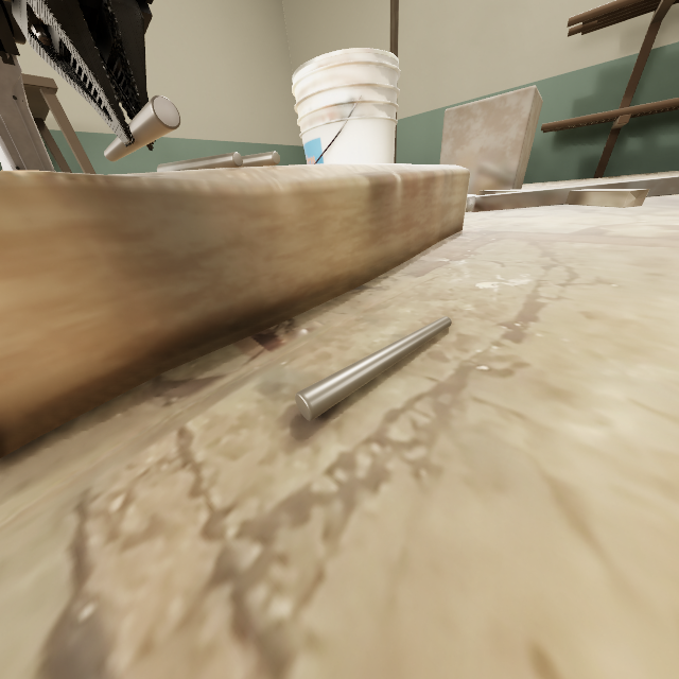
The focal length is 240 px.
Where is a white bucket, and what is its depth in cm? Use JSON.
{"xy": [352, 89], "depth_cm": 61.8}
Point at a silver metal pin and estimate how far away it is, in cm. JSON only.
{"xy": [326, 399], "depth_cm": 14.2}
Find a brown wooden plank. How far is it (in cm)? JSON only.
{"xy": [137, 299], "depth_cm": 17.8}
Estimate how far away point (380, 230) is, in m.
0.340
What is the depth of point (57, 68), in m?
0.185
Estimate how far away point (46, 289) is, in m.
0.145
